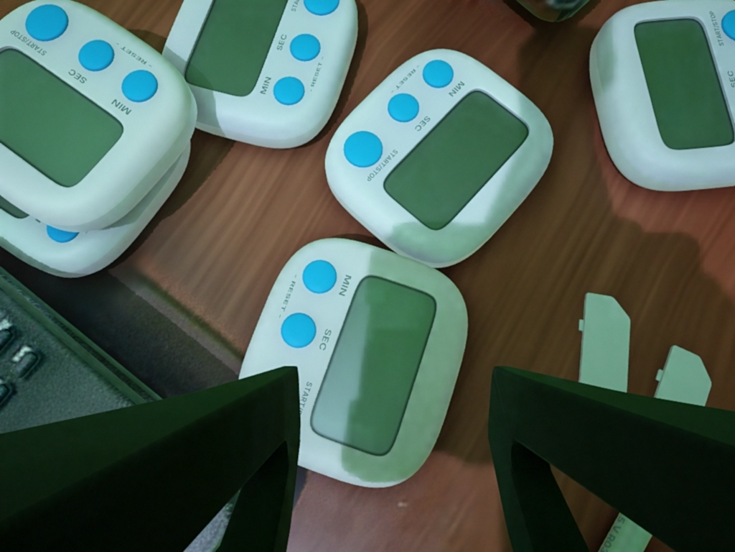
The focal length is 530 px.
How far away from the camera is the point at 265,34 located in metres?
0.195

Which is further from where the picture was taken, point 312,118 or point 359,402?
point 312,118

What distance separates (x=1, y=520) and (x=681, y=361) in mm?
204

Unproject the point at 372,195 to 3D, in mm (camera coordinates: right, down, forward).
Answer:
(2, -27, 178)

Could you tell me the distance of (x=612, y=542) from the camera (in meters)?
0.164

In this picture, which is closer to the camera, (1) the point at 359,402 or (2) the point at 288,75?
(1) the point at 359,402

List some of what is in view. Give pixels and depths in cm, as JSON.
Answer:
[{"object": "white battery cover", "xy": [605, 336], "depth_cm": 18.5}, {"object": "white timer", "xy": [363, 379], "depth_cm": 16.5}]

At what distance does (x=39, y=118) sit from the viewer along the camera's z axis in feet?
0.540

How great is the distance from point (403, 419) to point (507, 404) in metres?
0.082

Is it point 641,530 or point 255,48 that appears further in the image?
point 255,48

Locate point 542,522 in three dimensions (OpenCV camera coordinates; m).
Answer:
(0.024, 0.035, 0.074)

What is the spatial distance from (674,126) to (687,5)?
51 mm

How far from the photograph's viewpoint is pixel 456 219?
17.6 cm

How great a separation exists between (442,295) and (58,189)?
4.76 inches

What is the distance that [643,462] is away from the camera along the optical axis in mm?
45

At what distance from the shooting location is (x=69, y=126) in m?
0.164

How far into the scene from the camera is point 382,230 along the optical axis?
17.8 centimetres

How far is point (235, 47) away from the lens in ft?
0.635
